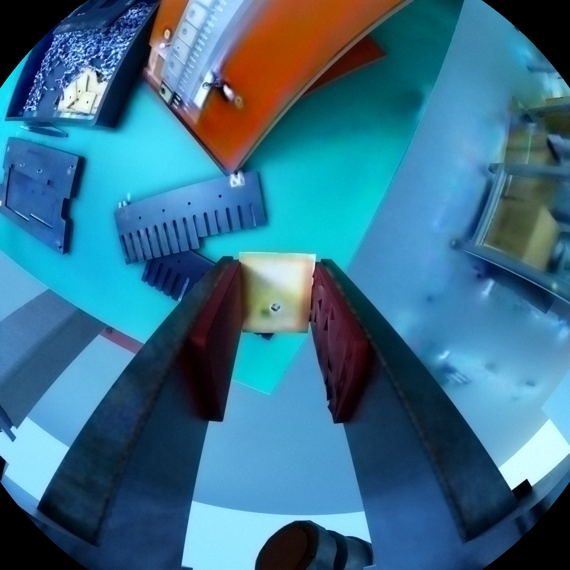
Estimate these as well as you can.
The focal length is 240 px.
Q: Depth estimate for the black work jig plate @ x=39, y=174, please.
A: About 159mm from the camera.
Q: Depth estimate for the small cream insulating tile @ x=288, y=275, please.
A: About 72mm from the camera.
Q: Depth estimate for the dark slotted plate @ x=169, y=236, please.
A: About 204mm from the camera.
Q: Test: the small cream insulating tile @ x=288, y=275 width greater than 53mm? Yes or no?
A: No.
